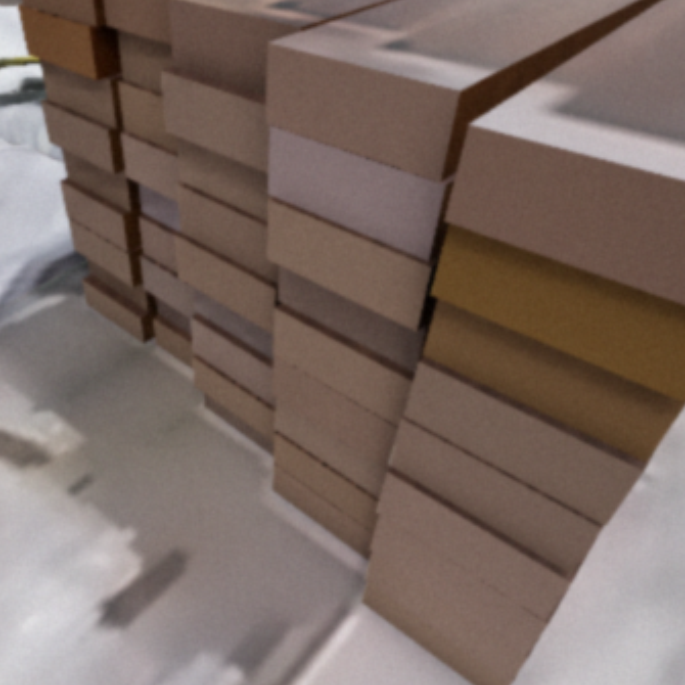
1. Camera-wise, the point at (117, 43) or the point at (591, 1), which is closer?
point at (591, 1)
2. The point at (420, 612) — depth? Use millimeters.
185
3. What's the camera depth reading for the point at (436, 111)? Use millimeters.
124
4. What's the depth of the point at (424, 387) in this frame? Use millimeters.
146
